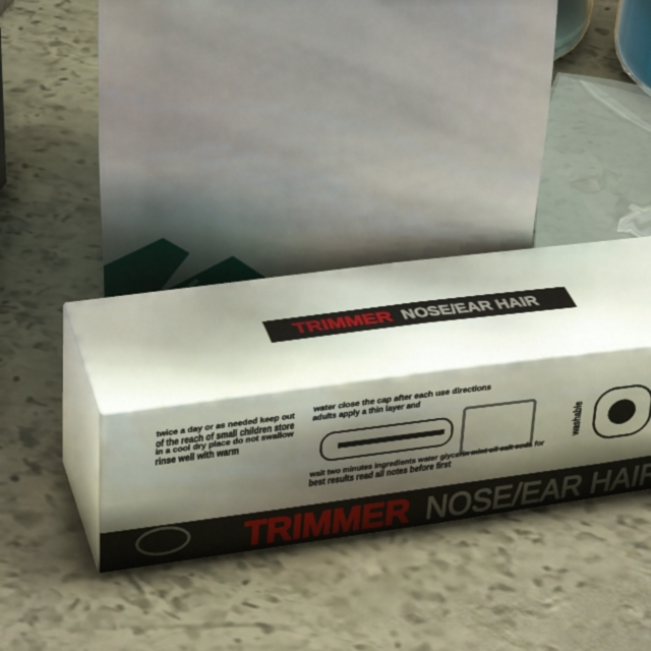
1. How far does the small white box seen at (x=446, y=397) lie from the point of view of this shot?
54.8 cm.
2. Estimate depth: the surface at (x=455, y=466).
55.9 cm.
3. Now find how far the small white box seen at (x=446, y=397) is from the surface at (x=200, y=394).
5.5 cm.
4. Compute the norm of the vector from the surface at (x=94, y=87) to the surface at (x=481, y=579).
22.5 cm.
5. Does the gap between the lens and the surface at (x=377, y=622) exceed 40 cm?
Yes.
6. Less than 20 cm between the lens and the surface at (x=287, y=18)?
No.
